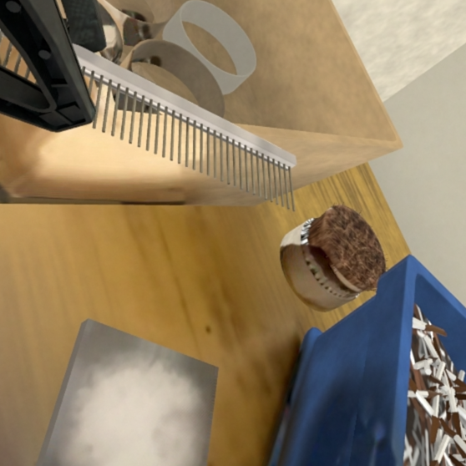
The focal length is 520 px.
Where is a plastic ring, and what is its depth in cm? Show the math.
Location: (212, 91)
Edges: (133, 47), (222, 92)
Span in pixels = √((222 − 133)² + (92 − 47)²) = 100 px
Real span ≈ 7.8 cm
Depth = focal length × real span / span in pixels = 520 × 7.8 / 100 = 40.6 cm
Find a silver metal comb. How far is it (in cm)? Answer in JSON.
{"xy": [272, 154], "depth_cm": 21.6}
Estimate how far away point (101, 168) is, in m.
0.297
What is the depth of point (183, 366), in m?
0.360
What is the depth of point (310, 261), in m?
0.472
